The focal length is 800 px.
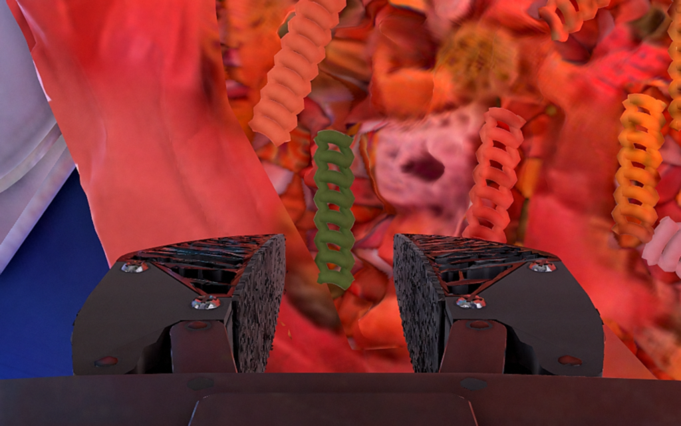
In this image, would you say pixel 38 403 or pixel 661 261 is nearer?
pixel 38 403

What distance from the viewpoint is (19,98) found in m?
0.285

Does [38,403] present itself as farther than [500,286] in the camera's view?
No

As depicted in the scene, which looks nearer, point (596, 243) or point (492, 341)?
point (492, 341)

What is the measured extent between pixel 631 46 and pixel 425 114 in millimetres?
72

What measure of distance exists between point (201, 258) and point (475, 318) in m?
0.058

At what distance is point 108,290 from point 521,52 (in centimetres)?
17.6

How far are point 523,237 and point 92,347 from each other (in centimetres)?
17.7

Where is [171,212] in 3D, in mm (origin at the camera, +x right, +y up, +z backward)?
(-54, 0, -258)

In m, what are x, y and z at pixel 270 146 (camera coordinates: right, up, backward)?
(-0.024, 0.023, -0.275)

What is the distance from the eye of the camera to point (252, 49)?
0.276 meters

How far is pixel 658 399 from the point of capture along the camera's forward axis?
67 mm

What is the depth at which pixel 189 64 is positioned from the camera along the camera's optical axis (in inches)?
10.10

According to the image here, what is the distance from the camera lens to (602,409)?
0.215 ft

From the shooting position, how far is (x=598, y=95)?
0.260 m

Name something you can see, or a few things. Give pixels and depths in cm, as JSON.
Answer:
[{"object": "green snack stick", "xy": [330, 176], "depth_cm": 25.6}, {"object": "orange snack stick", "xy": [281, 93], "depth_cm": 25.7}]

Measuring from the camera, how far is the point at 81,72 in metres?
0.255

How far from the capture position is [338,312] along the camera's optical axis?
0.267 m
